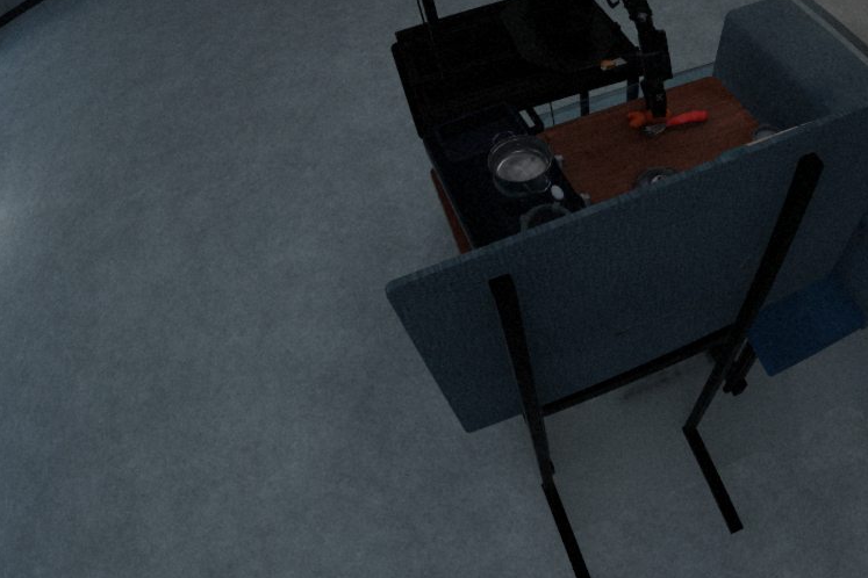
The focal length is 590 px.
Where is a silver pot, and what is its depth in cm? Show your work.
Pixel: (529, 166)
Endpoints: (488, 159), (550, 164)
Apparent size = √((550 - 488)² + (164 - 159)²) = 62 px
Real size ≈ 9.9 cm
Depth = focal length × real size / apparent size = 590 × 9.9 / 62 = 94.2 cm
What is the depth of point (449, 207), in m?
0.973
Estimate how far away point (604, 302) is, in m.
0.669
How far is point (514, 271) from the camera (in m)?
0.558
